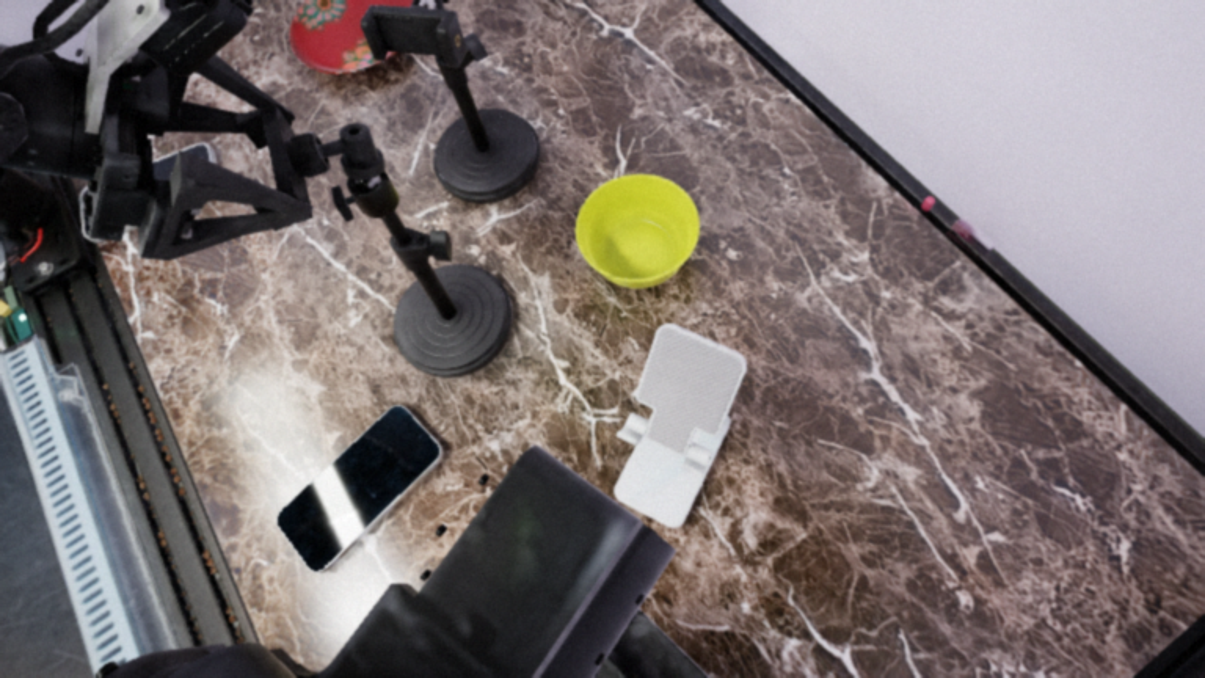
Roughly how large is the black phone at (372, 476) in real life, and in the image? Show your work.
Actual span ≈ 14.7 cm
Edge pixels: (294, 549), (425, 427)
Span in the image = sqrt((425 - 294)^2 + (549 - 427)^2) = 179 px
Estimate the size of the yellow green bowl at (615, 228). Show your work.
Actual span ≈ 10.9 cm
Edge pixels: (597, 269), (680, 186)
Span in the image = sqrt((680 - 597)^2 + (269 - 186)^2) = 117 px
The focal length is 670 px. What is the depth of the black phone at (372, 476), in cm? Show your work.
Distance = focal length * actual span / span in the image = 670 * 14.7 / 179 = 55.0 cm
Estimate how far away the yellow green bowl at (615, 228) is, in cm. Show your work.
Distance = focal length * actual span / span in the image = 670 * 10.9 / 117 = 62.4 cm
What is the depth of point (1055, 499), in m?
0.541
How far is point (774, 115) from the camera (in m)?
0.708
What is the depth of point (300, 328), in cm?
66.7
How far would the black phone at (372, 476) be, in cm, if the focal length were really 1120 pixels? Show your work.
Distance = focal length * actual span / span in the image = 1120 * 14.7 / 179 = 92.0 cm
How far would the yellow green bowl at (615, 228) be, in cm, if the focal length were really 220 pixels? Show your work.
Distance = focal length * actual span / span in the image = 220 * 10.9 / 117 = 20.5 cm
